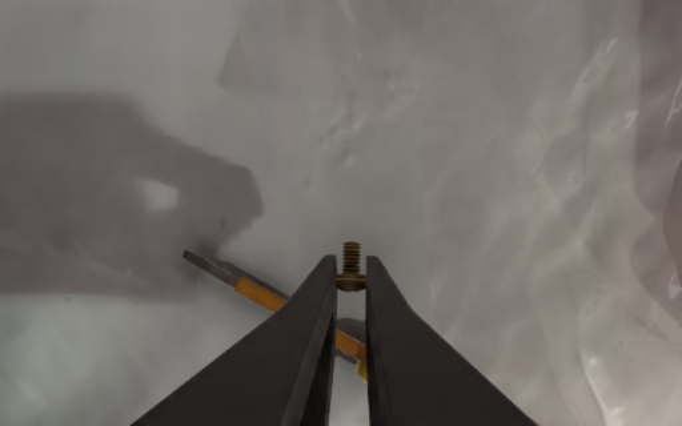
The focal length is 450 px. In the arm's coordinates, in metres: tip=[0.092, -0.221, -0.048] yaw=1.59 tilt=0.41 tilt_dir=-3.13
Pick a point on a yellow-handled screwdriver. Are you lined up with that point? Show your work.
Yellow-handled screwdriver: pixel (247, 292)
Spot straight below the gripper: (354, 236)
Offset right in the picture: about -0.037 m
Offset up in the picture: about -0.017 m
Picture right, in the arm's axes = (cos(yaw), sin(yaw)) = (cos(1.59), sin(1.59)) = (-0.019, 1.000)
Picture up, in the arm's axes = (-sin(yaw), cos(yaw)) = (-1.000, -0.019)
Move = offset right * picture right + offset up * picture up = -0.037 * (-0.019, 1.000) + (-0.017) * (-1.000, -0.019) = (0.018, -0.037) m
Target = tip + move = (0.092, -0.221) + (0.018, -0.037) = (0.110, -0.258) m
Length of the move = sqrt(0.018^2 + (-0.037)^2) = 0.041 m
Lined up (within 0.02 m)? 0.041 >= 0.02, so no
